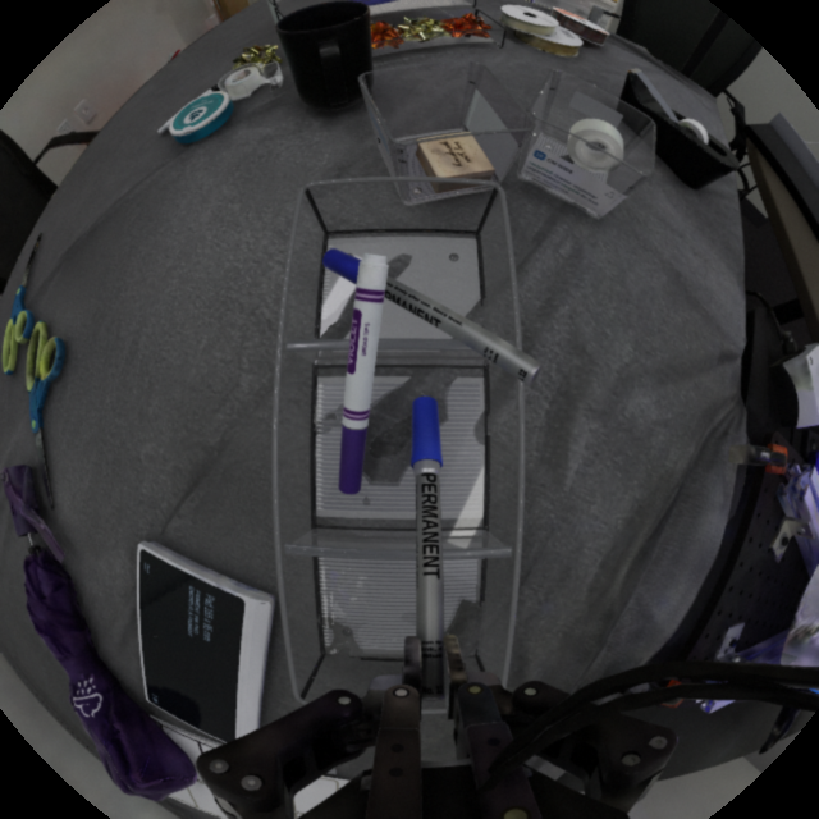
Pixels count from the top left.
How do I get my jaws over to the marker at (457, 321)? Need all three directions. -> Approximately 1.6 centimetres right, 16.1 centimetres up and 3.1 centimetres forward.
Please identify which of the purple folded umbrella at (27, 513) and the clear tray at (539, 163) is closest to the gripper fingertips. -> It's the clear tray.
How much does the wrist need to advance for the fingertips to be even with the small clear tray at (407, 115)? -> The small clear tray at (407, 115) is 5.6 centimetres ahead.
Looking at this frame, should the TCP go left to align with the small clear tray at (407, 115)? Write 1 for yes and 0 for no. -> 1
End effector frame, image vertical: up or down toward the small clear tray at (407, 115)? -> I'd say up.
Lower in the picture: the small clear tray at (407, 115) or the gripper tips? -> In the picture, the gripper tips appear lower than the small clear tray at (407, 115).
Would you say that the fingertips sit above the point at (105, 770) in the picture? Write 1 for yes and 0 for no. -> 1.
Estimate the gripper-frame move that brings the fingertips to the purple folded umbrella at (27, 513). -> In the end effector's own frame, reaching the purple folded umbrella at (27, 513) takes a move of 39.5 centimetres left, 1.1 centimetres up and 5.4 centimetres forward.
